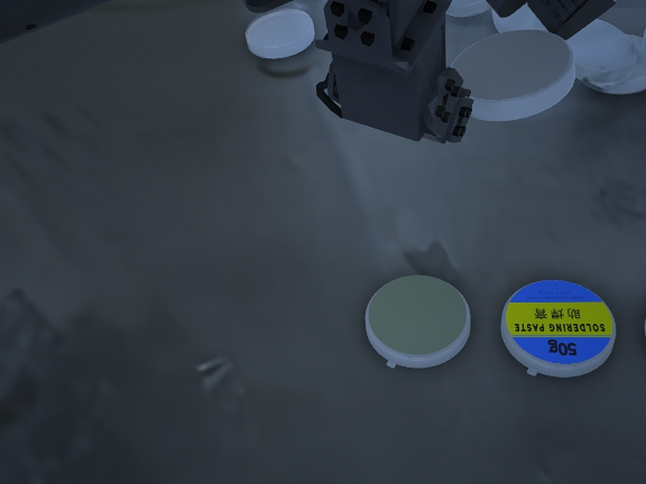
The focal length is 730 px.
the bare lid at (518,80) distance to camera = 30.2 centimetres
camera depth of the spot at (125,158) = 48.6 centimetres
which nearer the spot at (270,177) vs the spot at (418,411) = the spot at (418,411)
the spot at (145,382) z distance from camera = 36.7 centimetres
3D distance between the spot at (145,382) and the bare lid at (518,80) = 22.9 centimetres
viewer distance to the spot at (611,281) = 37.1 centimetres
